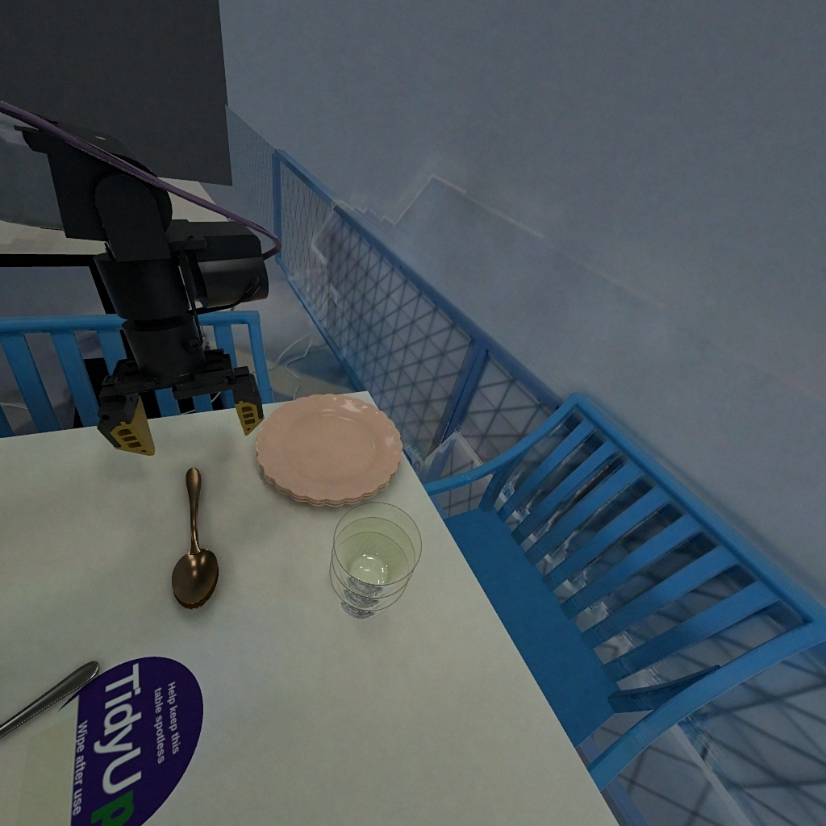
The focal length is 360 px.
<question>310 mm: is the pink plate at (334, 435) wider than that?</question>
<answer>no</answer>
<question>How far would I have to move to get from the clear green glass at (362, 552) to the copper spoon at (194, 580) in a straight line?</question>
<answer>approx. 186 mm</answer>
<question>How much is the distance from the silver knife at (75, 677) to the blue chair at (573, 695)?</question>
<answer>approx. 753 mm</answer>
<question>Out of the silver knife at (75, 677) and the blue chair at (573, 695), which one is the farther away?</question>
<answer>the blue chair</answer>
